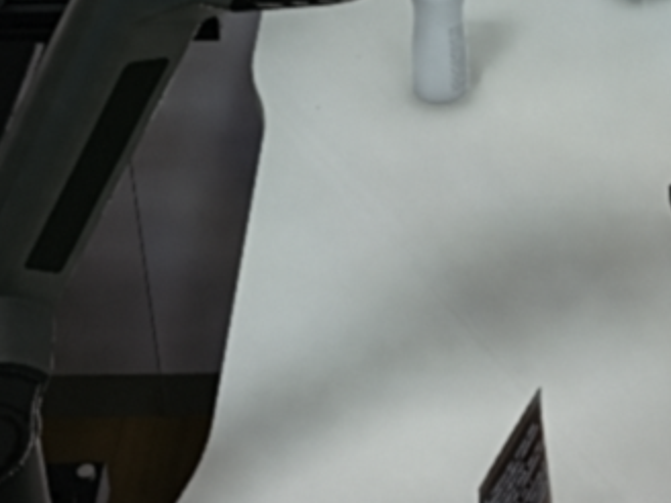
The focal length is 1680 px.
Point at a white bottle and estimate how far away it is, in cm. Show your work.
Location: (446, 68)
Edges: (411, 44), (465, 43)
Span in the image = √((465 − 411)² + (44 − 43)²) = 54 px
Real span ≈ 4.2 cm
Distance = focal length × real span / span in the image = 1680 × 4.2 / 54 = 130.7 cm
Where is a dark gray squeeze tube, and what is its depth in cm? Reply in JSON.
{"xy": [528, 465], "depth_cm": 83.9}
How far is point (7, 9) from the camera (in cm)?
133.7
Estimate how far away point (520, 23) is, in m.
1.411
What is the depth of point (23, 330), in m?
0.750
